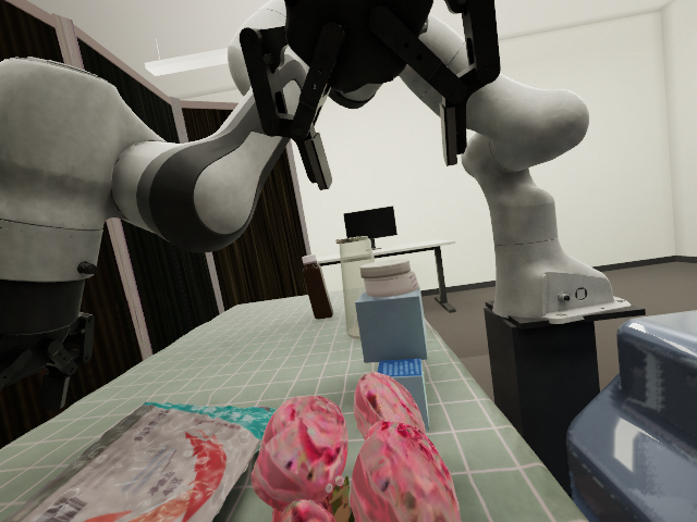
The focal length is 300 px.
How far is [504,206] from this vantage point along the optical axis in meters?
0.567

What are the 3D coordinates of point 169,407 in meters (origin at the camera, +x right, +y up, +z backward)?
(-0.218, -0.179, -0.371)

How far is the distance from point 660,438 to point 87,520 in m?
0.597

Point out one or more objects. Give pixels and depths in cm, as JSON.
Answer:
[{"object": "dark brown bottle", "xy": [310, 277], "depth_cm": 78.5}, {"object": "small round jar", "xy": [410, 278], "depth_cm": 34.8}, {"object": "light blue cube", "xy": [381, 324], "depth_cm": 34.1}, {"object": "pink roses", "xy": [313, 492], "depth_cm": 17.0}]

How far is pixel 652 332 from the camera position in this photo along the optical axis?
39.3cm

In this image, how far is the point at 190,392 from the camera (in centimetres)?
47.9

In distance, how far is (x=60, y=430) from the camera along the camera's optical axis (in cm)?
42.1

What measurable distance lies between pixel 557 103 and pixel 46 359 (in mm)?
718

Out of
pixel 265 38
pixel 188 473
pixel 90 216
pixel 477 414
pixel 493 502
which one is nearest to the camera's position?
pixel 265 38

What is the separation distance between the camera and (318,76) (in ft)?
0.585

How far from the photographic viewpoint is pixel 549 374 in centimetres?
55.2

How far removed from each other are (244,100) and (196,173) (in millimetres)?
110

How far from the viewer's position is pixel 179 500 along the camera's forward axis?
0.221 m

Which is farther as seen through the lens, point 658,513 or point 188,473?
point 658,513

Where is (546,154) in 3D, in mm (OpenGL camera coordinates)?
(327, 175, -502)

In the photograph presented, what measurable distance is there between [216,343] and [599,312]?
0.784 m

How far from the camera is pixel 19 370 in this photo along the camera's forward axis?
0.264 meters
